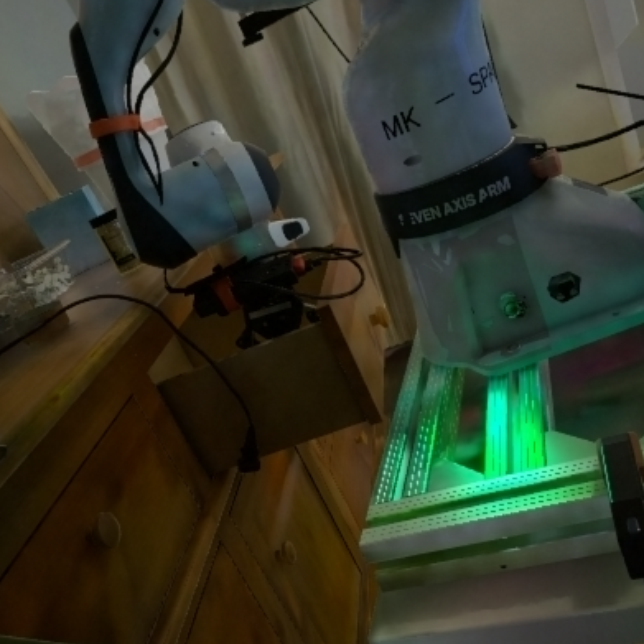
Prompt: Does the surface at (513,572) appear deeper in the image than the power cord located at (252,462)? True or false?
Response: false

Prompt: Distance of the surface at (264,188) from the lens? Round it.
Response: ~80 cm

Prompt: In this picture, how far from the camera is the surface at (373,150)? Round it.
Response: ~53 cm

Prompt: closer one? the surface at (384,2) / the surface at (238,193)
Response: the surface at (384,2)

Prompt: What is the distance between the camera and the surface at (208,10)? Round it.
Response: ~236 cm

Prompt: I'm wondering how far the surface at (208,10) is from the power cord located at (252,462). Round it.
Response: ~190 cm

Prompt: From the camera, how far is the surface at (350,111)? Round it.
Response: ~53 cm

